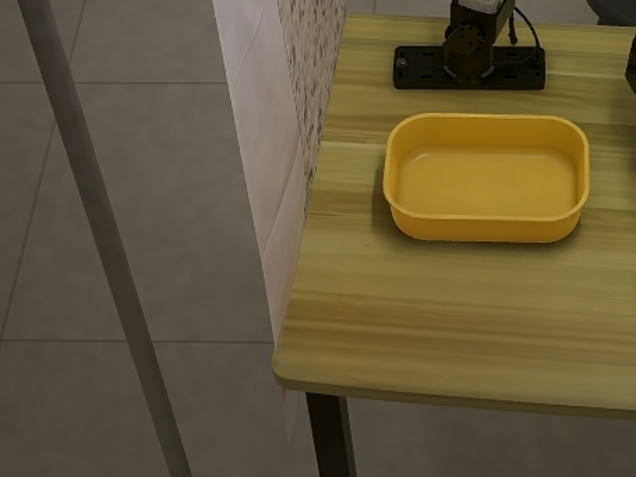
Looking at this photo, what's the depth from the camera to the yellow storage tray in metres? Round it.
1.9 m
